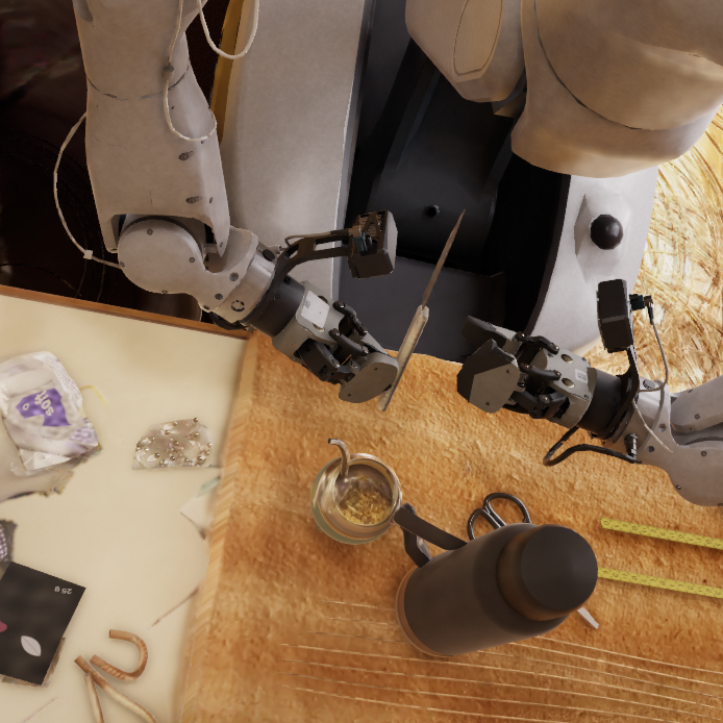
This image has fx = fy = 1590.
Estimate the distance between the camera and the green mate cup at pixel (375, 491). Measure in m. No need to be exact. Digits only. 1.5
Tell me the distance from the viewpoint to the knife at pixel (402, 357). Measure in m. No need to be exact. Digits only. 1.5
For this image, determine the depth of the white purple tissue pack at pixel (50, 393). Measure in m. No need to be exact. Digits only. 1.5
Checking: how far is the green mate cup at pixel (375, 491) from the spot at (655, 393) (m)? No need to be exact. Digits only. 0.3
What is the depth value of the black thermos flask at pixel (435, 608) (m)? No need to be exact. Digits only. 1.4
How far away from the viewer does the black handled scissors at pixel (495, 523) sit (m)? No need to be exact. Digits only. 1.6
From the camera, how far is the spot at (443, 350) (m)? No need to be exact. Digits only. 2.2
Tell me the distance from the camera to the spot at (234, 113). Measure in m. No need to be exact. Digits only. 2.1
